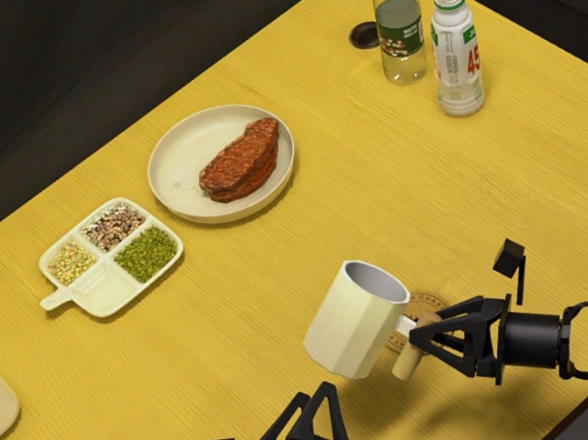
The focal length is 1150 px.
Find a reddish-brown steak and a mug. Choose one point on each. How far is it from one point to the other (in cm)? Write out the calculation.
Reddish-brown steak: pixel (218, 175), depth ≈ 159.8 cm
Mug: pixel (344, 325), depth ≈ 122.3 cm
Offset in the image plane ≈ 27.1 cm
Depth offset = 159.8 − 122.3 = 37.5 cm
Straight-line distance = √(offset in the image plane² + depth offset²) = √(27.1² + 37.5²) = 46.3 cm
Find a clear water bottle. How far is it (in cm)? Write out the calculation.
Pixel: (396, 57)
Opposite edges: (378, 35), (423, 29)
Size in the image = √((423 − 378)² + (35 − 29)²) = 45 px
Actual size ≈ 6.2 cm
Distance from the camera = focal length × actual size ÷ size in the image = 1150 × 6.2 ÷ 45 = 158.4 cm
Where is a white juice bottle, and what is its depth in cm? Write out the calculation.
Pixel: (464, 95)
Opposite edges: (432, 51), (477, 46)
Size in the image = √((477 − 432)² + (51 − 46)²) = 45 px
Actual size ≈ 6.1 cm
Distance from the camera = focal length × actual size ÷ size in the image = 1150 × 6.1 ÷ 45 = 155.9 cm
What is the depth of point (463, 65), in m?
1.549
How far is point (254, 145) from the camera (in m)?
1.614
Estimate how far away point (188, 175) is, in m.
1.650
